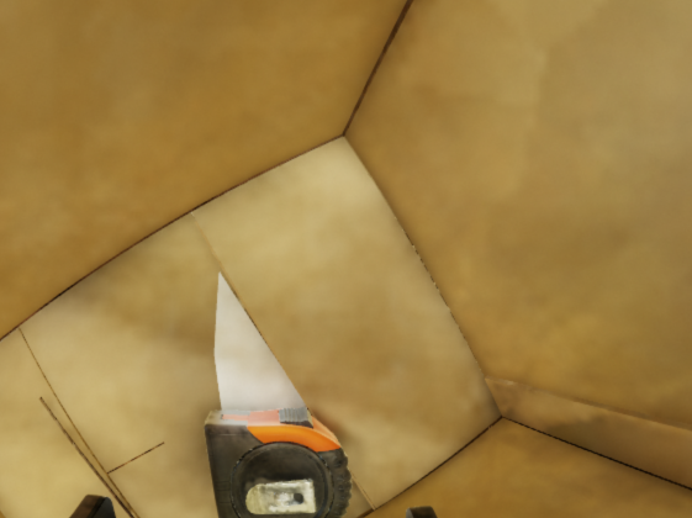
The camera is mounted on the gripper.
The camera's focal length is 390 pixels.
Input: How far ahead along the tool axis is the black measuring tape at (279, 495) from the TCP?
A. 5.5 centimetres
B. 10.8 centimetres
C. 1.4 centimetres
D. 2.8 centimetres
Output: A
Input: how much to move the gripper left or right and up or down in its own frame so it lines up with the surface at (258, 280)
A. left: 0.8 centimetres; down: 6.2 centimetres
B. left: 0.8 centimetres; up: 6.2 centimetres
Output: B
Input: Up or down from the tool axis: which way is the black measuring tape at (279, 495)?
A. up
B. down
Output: B
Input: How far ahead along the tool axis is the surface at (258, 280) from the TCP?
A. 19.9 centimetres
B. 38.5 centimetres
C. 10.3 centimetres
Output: C
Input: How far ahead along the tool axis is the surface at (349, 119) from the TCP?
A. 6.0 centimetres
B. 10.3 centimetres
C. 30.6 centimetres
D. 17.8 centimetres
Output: B
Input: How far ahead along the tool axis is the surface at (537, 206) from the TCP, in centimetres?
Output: 1.4 centimetres.
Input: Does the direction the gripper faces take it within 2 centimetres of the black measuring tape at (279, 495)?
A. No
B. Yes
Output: A
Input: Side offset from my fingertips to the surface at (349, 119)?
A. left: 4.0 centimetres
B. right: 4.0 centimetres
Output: B
